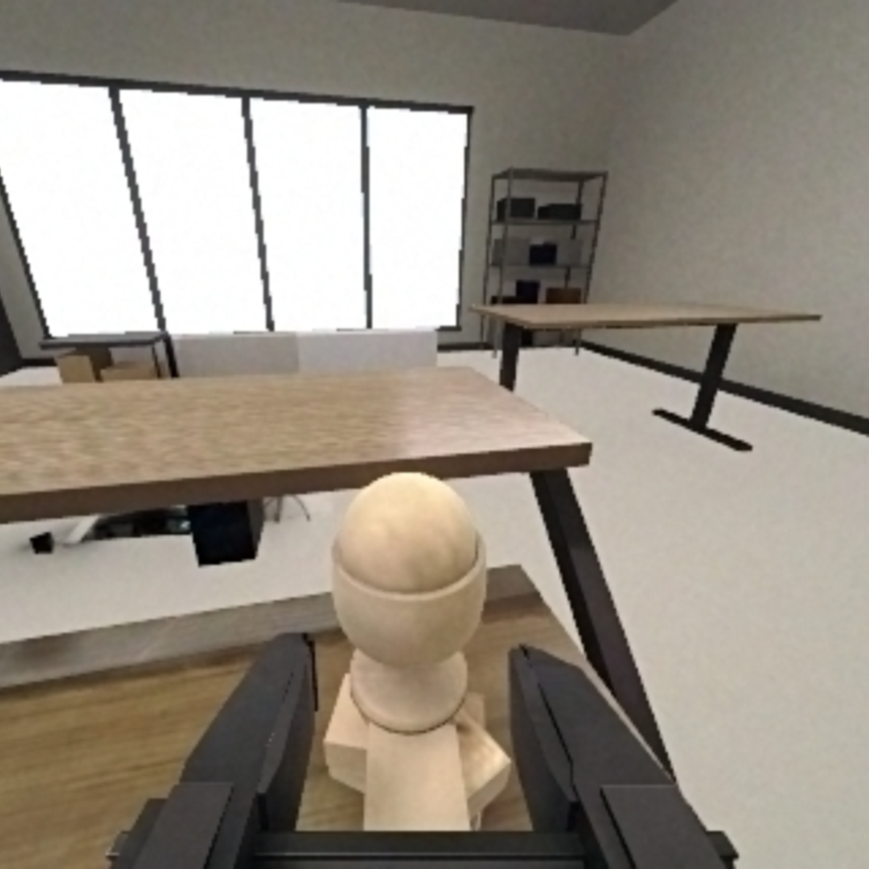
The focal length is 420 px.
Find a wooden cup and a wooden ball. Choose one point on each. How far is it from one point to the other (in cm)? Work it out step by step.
Wooden cup: at (427, 661), depth ≈ 11.7 cm
Wooden ball: at (408, 525), depth ≈ 11.0 cm
Difference in the image plane ≈ 4.0 cm
Depth difference = 11.7 − 11.0 = 0.7 cm
Straight-line distance = √(difference in the image plane² + depth difference²) = √(4.0² + 0.7²) = 4.1 cm
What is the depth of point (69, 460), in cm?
21.3
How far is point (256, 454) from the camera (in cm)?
22.0
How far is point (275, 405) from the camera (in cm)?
29.6
